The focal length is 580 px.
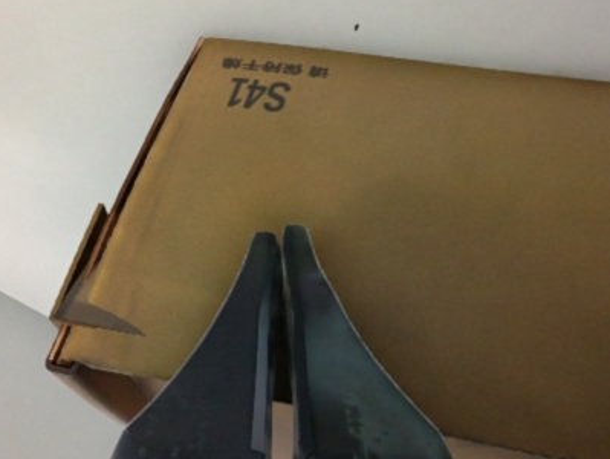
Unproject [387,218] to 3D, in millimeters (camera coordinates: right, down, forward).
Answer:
(24, -3, 167)

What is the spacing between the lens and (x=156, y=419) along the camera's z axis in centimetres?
8.7

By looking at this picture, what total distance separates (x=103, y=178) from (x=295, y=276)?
0.768 feet

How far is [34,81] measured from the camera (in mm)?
262

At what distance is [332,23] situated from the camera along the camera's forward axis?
19.9cm

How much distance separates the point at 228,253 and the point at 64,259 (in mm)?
325

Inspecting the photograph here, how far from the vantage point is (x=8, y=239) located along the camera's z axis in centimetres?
43.3

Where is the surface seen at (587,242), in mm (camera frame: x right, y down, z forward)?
(77, 4, 161)

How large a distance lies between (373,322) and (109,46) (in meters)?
0.161

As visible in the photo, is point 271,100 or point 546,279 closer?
point 546,279

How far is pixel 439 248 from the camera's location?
161 millimetres

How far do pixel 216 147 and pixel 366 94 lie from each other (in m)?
0.054

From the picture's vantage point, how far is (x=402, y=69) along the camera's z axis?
0.201m

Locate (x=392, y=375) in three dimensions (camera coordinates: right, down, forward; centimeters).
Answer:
(2.1, 3.6, 14.2)

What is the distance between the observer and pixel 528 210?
167mm

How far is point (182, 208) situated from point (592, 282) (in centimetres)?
11.5

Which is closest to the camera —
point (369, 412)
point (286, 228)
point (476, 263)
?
point (369, 412)

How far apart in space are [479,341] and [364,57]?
10.9 centimetres

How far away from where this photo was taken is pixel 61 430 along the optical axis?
58.9 cm

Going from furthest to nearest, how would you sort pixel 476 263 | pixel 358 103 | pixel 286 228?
pixel 358 103
pixel 476 263
pixel 286 228

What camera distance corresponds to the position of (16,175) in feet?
1.125

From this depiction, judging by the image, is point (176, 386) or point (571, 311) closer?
point (176, 386)
